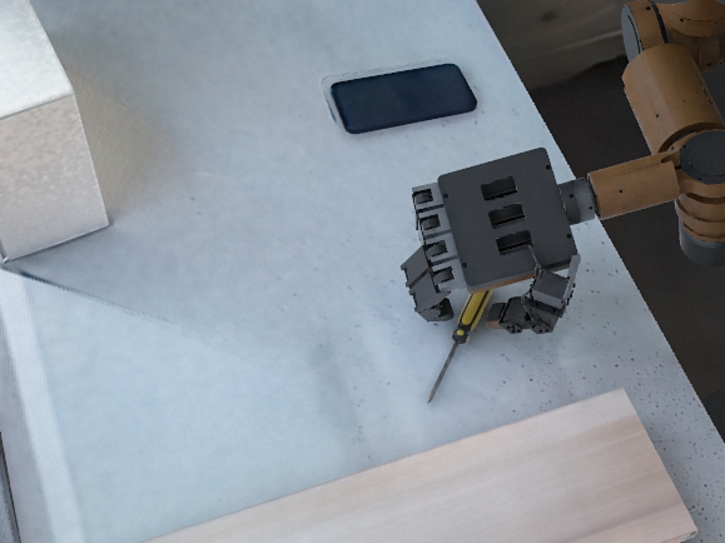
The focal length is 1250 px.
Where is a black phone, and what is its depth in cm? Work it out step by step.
Pixel: (406, 100)
Edges: (336, 110), (469, 86)
Apparent size = √((469 − 336)² + (110 − 86)²) = 135 px
Actual size ≈ 17.4 cm
Depth = focal length × actual size / apparent size = 1250 × 17.4 / 135 = 161.1 cm
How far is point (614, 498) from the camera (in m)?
1.226
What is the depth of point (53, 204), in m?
1.416
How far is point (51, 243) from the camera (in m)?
1.467
